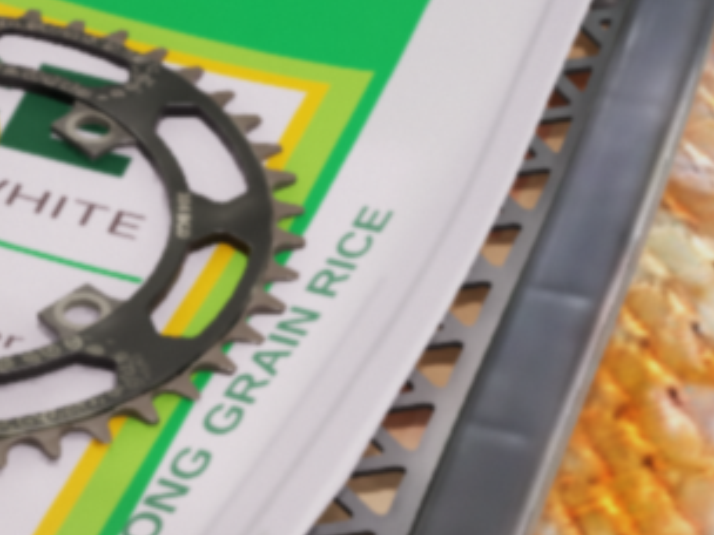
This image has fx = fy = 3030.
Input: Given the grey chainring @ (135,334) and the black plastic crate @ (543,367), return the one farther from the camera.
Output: grey chainring
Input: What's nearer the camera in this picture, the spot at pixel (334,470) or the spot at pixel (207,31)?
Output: spot at pixel (334,470)
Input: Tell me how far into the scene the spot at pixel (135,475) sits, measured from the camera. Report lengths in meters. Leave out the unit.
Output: 0.672
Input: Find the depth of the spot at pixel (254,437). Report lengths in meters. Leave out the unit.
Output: 0.681
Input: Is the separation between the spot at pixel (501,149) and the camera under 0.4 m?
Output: no
